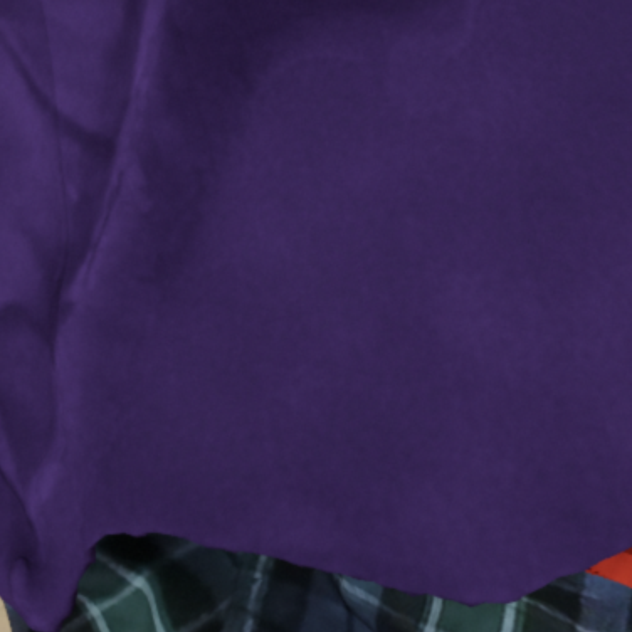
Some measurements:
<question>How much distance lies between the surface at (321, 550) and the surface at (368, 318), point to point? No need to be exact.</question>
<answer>about 2 inches</answer>
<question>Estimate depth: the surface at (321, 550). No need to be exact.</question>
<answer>about 6 inches</answer>
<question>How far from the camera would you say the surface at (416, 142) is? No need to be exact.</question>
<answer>about 7 inches</answer>
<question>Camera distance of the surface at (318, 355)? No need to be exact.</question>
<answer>about 7 inches</answer>
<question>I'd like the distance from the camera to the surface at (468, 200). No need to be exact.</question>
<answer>about 7 inches</answer>
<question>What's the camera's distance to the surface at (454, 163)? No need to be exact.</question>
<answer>about 7 inches</answer>
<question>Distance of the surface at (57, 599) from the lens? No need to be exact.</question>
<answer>about 7 inches</answer>
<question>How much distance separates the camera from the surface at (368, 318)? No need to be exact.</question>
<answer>about 7 inches</answer>
